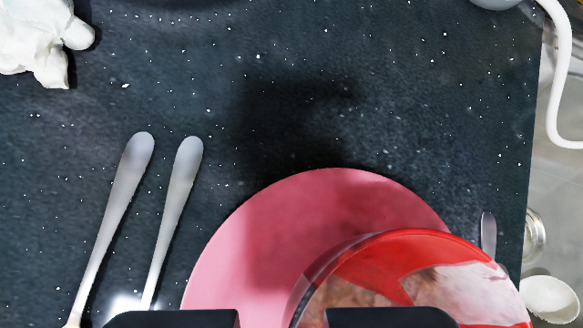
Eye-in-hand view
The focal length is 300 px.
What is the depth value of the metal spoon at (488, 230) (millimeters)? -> 271 mm.
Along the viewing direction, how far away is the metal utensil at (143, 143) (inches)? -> 8.4 in.
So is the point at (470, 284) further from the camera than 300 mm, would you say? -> Nope.
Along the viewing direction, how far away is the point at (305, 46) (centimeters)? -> 25.9 cm.
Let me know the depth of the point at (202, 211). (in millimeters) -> 221 mm.
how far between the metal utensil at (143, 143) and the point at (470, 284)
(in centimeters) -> 22.3 cm.
